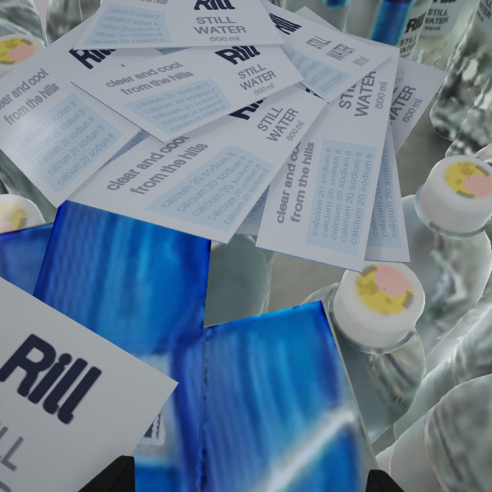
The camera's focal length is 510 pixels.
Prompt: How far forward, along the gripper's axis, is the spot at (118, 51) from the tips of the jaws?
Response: ~130 millimetres

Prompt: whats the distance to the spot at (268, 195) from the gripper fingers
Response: ~91 millimetres

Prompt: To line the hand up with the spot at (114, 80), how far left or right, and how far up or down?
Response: left: 55 millimetres, up: 76 millimetres

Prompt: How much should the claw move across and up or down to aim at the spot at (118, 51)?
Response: left: 58 millimetres, up: 87 millimetres

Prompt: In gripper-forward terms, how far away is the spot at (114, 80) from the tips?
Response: ~114 millimetres

